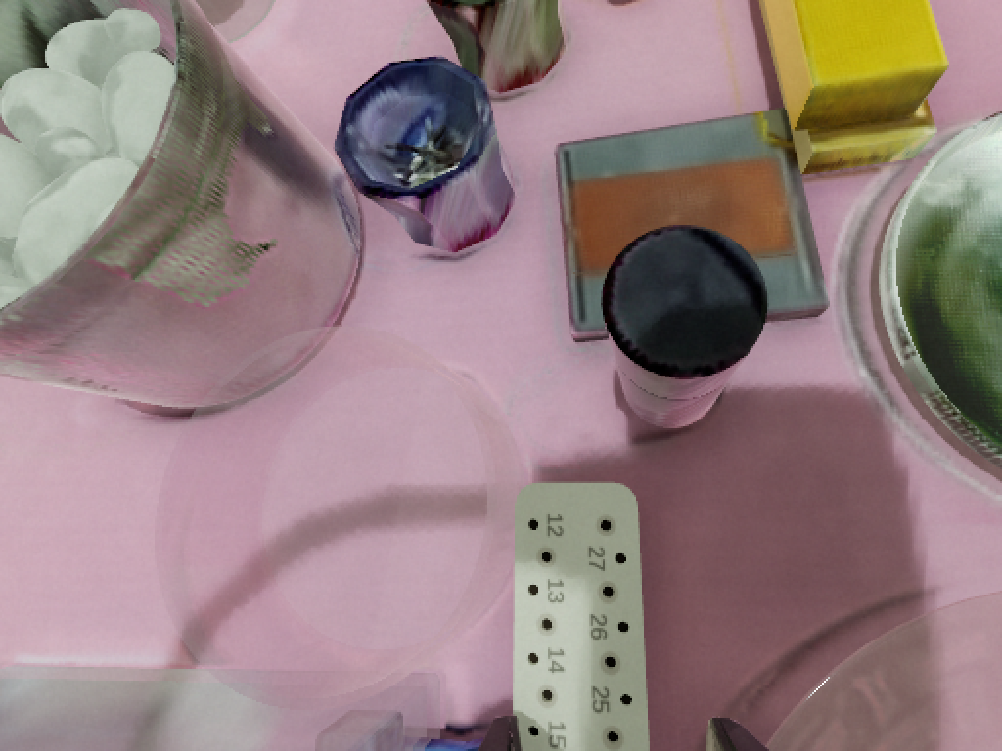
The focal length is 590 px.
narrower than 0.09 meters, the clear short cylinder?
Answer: Yes
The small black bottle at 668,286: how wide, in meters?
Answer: 0.018 meters
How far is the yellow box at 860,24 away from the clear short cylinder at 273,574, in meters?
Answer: 0.152 meters
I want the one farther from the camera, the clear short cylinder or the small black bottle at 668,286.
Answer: The clear short cylinder
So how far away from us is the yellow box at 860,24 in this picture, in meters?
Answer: 0.105 meters
